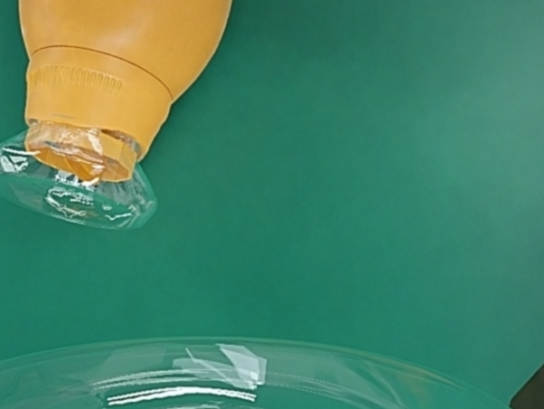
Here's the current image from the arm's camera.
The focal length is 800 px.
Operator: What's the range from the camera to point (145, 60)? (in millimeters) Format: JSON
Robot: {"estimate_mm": 296}
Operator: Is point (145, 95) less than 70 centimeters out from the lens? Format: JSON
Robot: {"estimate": true}
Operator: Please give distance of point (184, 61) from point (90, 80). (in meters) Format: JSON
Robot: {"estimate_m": 0.04}
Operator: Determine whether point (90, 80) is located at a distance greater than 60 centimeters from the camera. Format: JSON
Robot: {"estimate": false}
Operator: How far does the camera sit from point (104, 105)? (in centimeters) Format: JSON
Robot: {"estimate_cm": 29}
